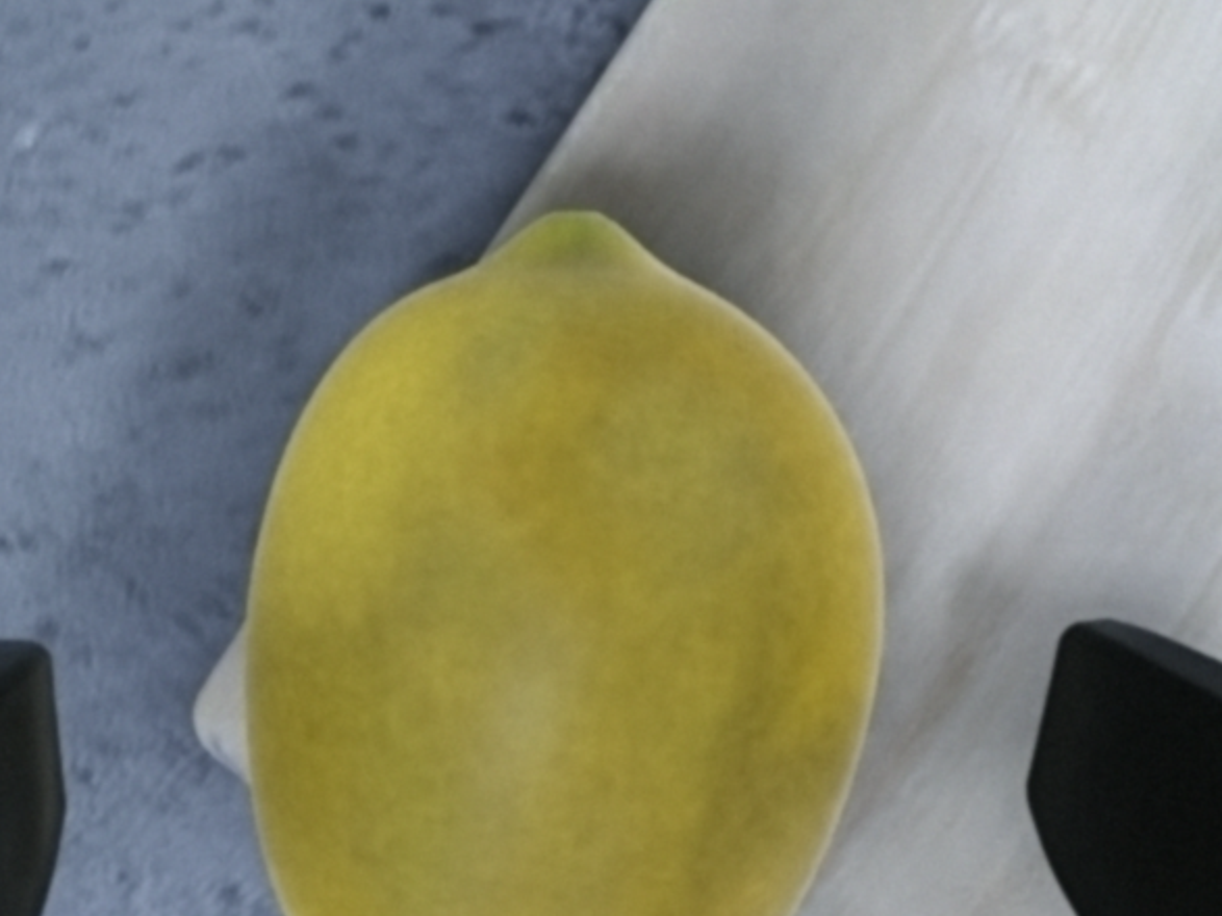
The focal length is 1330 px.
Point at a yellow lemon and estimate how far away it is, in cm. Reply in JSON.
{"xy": [669, 581], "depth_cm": 9.8}
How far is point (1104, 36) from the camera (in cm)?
14.7
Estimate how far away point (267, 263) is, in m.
0.198
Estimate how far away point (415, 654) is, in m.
0.099
